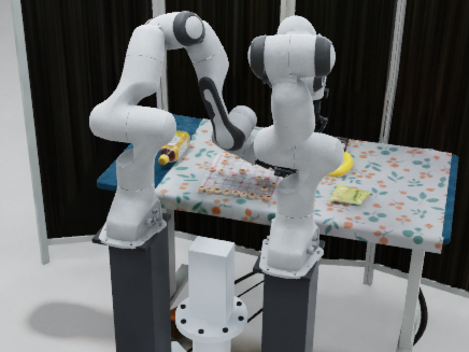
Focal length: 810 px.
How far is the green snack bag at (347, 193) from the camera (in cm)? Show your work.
True span ≈ 12.3 cm
Opposite edges: (332, 193), (368, 195)
Span in the image = √((368 − 332)² + (195 − 193)²) = 36 px
Distance = focal length × true span ÷ span in the image = 810 × 12.3 ÷ 36 = 276.8 cm
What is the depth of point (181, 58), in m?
3.244
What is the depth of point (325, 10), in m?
2.997
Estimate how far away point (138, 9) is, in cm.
315.9
